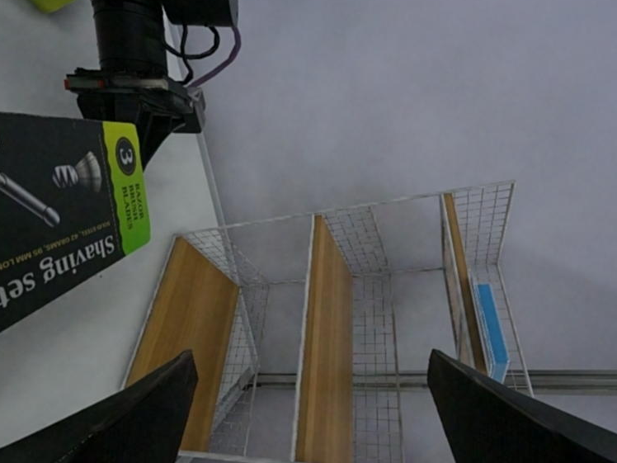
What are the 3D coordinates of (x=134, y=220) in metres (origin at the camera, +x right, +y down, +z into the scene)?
(-0.140, -0.008, 0.269)

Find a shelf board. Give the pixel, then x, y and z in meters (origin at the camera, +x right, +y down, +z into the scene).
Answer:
(327, 417), at (0.021, 0.212, 0.368)

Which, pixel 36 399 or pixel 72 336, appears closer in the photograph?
pixel 36 399

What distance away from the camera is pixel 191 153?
0.62m

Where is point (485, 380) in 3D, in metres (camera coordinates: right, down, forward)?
(0.048, 0.041, 0.088)

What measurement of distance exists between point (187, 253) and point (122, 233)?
30.0 centimetres

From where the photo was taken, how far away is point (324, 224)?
0.47 m

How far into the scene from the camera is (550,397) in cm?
54.9

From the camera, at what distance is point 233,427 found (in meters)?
0.62

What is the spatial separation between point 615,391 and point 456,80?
0.56 meters

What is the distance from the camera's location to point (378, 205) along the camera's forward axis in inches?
24.18

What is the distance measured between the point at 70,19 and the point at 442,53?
0.52 m

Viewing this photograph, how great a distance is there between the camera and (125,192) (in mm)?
258

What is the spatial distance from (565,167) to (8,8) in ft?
2.42

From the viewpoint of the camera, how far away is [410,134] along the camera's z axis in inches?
22.74

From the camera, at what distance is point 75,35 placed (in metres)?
0.44

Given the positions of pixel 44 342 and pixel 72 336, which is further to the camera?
pixel 72 336

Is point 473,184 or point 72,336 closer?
point 72,336
